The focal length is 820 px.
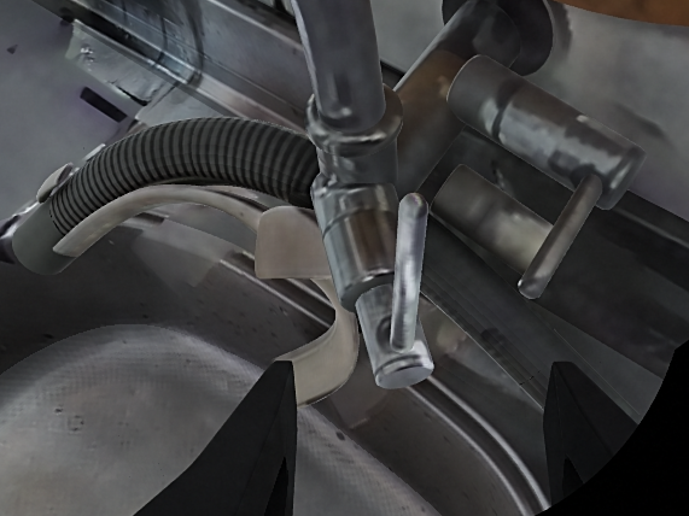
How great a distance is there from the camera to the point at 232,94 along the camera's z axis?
1.365ft

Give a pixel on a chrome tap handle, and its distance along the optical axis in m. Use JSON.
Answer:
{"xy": [397, 303], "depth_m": 0.195}

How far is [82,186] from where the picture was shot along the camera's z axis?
11.91 inches

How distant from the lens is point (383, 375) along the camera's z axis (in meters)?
0.211

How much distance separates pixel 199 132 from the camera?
0.279 metres

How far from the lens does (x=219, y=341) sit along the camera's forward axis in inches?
17.09

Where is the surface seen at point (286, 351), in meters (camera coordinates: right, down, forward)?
(-0.028, 0.046, 0.401)

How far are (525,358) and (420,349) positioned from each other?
74mm

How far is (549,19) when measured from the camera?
266 millimetres

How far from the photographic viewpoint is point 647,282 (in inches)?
12.07

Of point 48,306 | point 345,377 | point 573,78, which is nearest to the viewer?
point 573,78

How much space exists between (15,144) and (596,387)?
37.2 cm

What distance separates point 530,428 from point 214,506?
244 mm

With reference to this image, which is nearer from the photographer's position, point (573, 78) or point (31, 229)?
point (573, 78)

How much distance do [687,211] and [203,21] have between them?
0.239 metres

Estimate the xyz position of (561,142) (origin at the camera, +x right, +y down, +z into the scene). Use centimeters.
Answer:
(6.3, -3.3, 23.5)

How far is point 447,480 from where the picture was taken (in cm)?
35.7

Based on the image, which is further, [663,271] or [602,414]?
[663,271]
